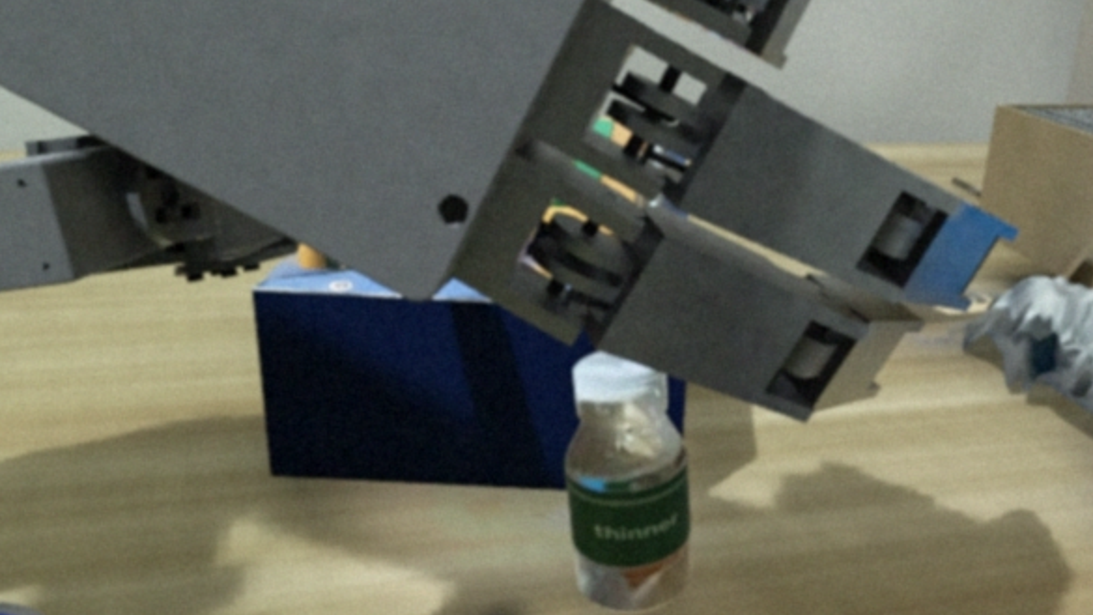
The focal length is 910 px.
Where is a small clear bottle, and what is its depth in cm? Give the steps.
Location: (623, 548)
Endpoints: (570, 519), (690, 512)
Size in pixels = √((690 − 570)² + (519 − 512)²) = 120 px
Physical size ≈ 4.1 cm
Depth = focal length × physical size ÷ size in pixels = 910 × 4.1 ÷ 120 = 31.1 cm
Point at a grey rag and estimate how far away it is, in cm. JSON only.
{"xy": [1075, 337], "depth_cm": 50.3}
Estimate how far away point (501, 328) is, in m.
0.342
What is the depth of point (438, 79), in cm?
14.8
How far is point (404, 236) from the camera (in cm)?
15.3
